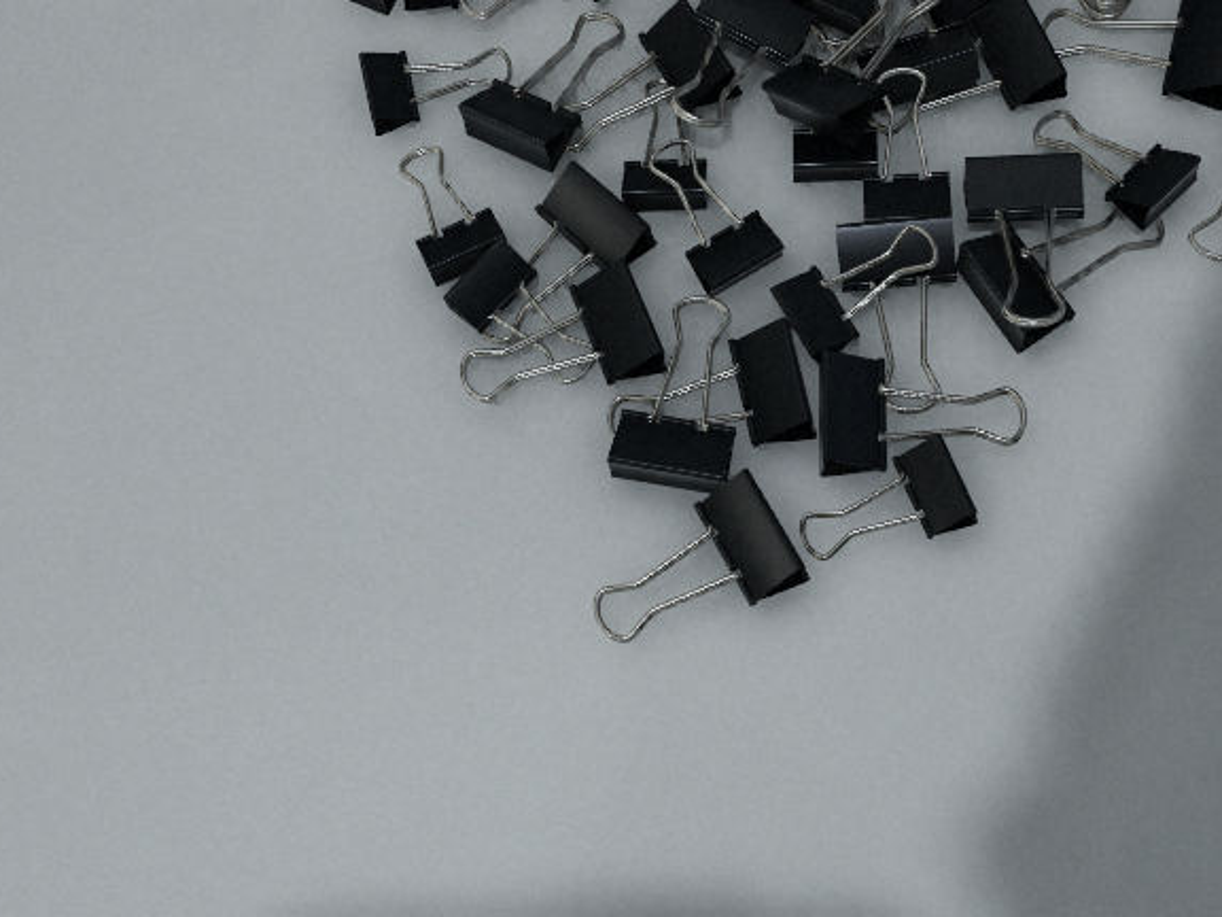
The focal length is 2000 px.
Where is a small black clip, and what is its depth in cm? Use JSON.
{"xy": [720, 270], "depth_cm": 43.9}
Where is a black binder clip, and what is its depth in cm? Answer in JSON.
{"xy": [588, 215], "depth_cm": 44.9}
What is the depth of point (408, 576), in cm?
43.0
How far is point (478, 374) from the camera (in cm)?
44.6
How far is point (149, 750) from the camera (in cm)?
42.3
